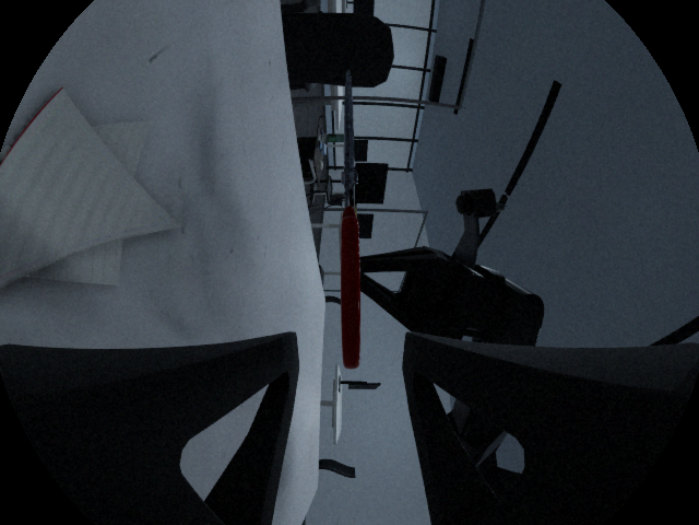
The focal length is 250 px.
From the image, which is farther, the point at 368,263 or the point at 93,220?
the point at 368,263

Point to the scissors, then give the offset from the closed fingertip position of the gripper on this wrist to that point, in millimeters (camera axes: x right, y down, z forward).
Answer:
(353,259), offset (2, -30, 53)

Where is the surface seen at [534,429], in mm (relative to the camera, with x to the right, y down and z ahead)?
(20, 18, 18)

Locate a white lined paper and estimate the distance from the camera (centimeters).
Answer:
[71, 269], 5.6 centimeters

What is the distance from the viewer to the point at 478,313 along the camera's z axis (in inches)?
7.90

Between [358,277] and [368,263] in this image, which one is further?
[368,263]

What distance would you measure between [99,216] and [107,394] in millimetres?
109

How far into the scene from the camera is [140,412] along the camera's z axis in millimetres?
15

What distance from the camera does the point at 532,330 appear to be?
0.647 feet

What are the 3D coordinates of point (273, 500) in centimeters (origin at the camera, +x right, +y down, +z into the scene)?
(-1.8, 5.8, 4.0)

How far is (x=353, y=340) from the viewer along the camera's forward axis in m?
0.130

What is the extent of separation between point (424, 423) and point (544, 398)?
0.044 metres

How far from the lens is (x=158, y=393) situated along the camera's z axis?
1.8cm

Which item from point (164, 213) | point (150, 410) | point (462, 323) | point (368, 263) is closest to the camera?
point (150, 410)

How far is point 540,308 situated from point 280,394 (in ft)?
0.790

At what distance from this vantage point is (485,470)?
11.22 inches

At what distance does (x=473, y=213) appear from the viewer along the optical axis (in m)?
0.199

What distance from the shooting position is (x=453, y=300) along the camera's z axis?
202mm

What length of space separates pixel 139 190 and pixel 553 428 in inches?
6.24
